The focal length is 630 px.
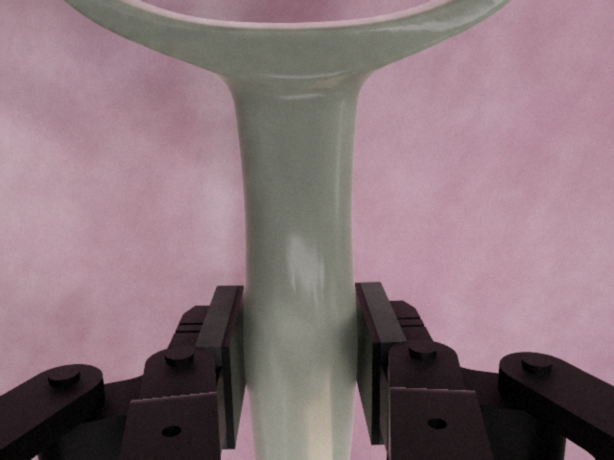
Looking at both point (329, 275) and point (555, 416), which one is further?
point (329, 275)

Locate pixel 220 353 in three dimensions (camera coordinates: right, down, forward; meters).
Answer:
(-0.016, 0.023, 0.118)

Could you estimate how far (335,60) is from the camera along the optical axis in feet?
0.364

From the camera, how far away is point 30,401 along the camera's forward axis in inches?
3.86

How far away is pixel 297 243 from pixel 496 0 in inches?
2.25

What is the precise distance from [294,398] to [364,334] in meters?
0.023

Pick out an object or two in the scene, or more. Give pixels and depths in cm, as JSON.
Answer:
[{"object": "lint roller", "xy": [296, 293], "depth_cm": 12.6}]

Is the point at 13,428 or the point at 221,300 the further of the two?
the point at 221,300

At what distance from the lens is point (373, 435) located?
12.4cm

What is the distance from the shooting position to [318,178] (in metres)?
0.118

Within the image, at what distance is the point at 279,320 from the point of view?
5.08 inches

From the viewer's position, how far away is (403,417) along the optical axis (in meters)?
0.083

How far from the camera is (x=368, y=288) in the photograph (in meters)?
0.146

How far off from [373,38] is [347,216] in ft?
0.111

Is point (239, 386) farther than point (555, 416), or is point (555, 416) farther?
point (239, 386)

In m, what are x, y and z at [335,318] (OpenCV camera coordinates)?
(0.006, 0.018, 0.130)

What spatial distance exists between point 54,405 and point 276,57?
2.67 inches

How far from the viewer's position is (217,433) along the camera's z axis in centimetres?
8.0
